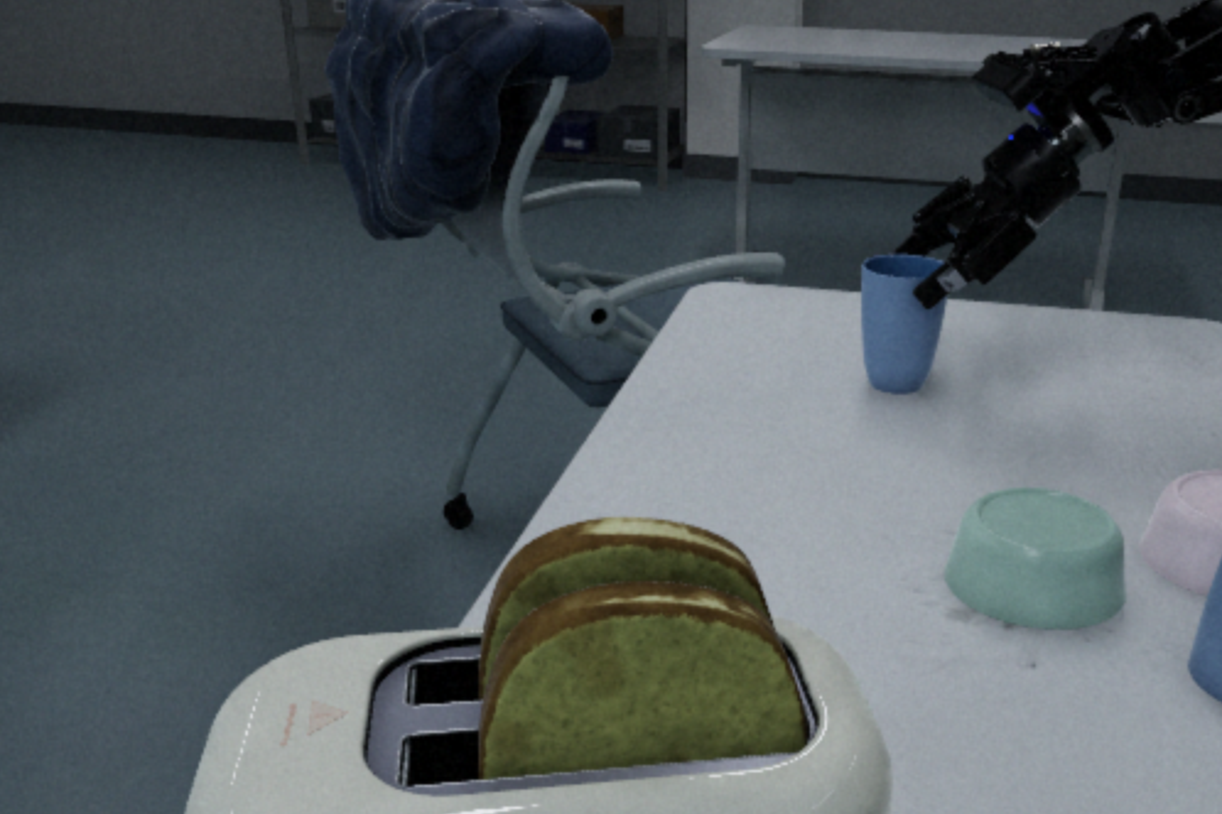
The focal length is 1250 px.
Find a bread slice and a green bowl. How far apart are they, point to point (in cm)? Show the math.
Bread slice: at (658, 636), depth ≈ 38.2 cm
Green bowl: at (1063, 550), depth ≈ 75.7 cm
Offset across the image ≈ 22.9 cm
Depth offset = 75.7 − 38.2 = 37.5 cm
Total distance = √(offset across the image² + depth offset²) = √(22.9² + 37.5²) = 43.9 cm
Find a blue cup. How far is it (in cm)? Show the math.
Pixel: (891, 285)
Edge pixels: (904, 254), (904, 394)
Span in the image = 394 − 254 = 140 px
Physical span ≈ 12.6 cm
Distance from the camera = focal length × physical span ÷ span in the image = 1250 × 12.6 ÷ 140 = 112.5 cm
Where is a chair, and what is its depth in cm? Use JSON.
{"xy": [411, 69], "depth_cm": 172.0}
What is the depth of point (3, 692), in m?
1.95
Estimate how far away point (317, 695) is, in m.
0.41
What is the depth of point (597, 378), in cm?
194.4
